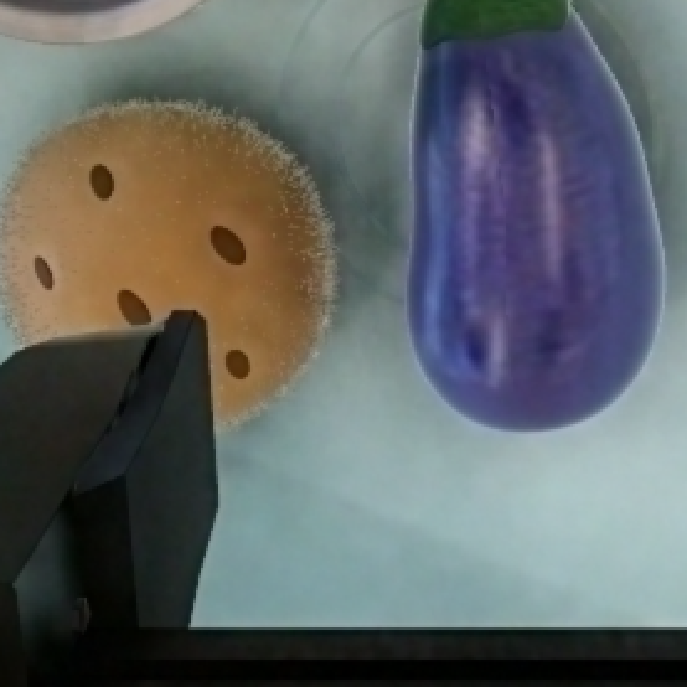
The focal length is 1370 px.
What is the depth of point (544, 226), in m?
0.19
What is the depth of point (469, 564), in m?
0.25
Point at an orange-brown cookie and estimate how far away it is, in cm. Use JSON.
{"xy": [241, 251], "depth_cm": 20.7}
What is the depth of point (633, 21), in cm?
20.8
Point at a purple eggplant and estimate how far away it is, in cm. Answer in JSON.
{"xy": [529, 244], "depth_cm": 18.7}
